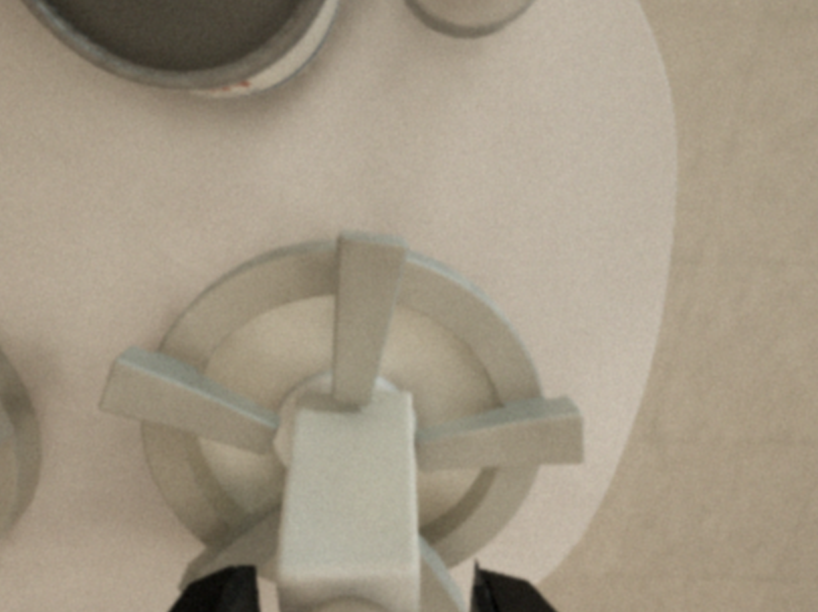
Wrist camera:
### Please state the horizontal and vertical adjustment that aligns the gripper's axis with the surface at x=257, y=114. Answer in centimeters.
left 2.8 cm; up 10.0 cm

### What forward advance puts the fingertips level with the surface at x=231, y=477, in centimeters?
roughly 6.0 cm

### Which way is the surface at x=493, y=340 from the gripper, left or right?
right

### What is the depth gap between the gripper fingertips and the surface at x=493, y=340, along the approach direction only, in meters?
roughly 0.050 m

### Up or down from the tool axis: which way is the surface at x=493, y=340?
up

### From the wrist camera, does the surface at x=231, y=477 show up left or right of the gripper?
left

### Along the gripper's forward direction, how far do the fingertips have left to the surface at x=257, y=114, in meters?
roughly 0.060 m

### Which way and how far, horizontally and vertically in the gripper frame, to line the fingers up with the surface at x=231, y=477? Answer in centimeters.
left 4.7 cm; down 1.9 cm

